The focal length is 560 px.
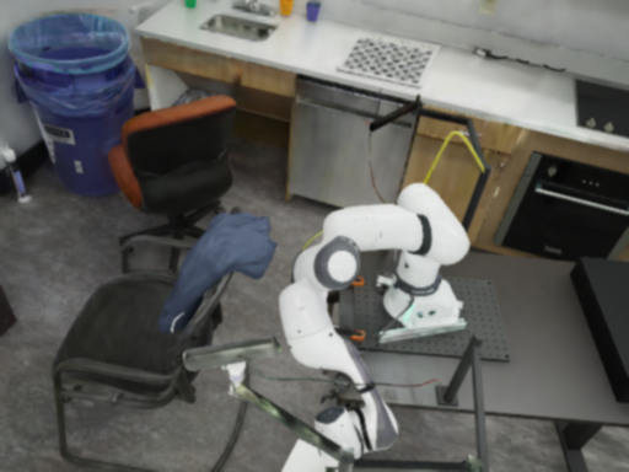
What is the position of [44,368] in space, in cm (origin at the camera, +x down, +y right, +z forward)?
(56.1, -114.5, 237.2)

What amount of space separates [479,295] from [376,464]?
2.934 ft

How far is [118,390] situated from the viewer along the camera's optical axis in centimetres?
178.3

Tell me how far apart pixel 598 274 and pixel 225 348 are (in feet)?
4.346

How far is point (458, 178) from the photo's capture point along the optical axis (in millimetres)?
2795

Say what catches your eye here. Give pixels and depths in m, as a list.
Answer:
- blue garment [227,237]: 1.589 m
- black chair [146,369]: 1.920 m

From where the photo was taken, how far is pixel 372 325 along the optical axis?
1.661 metres

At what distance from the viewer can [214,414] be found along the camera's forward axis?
229.3 centimetres

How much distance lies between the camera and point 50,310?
2584 mm

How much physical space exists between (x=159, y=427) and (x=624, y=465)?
191.1 centimetres

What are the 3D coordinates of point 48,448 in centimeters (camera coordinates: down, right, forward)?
(81.0, -101.6, 213.4)

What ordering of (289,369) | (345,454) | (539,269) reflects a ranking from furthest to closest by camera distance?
(289,369)
(539,269)
(345,454)

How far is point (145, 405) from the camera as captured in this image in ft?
5.923

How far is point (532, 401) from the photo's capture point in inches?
60.53

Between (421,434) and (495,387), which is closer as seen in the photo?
(495,387)

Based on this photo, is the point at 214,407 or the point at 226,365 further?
the point at 214,407

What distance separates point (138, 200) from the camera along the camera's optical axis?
2.454m

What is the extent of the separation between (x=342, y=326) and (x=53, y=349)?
149.5 centimetres
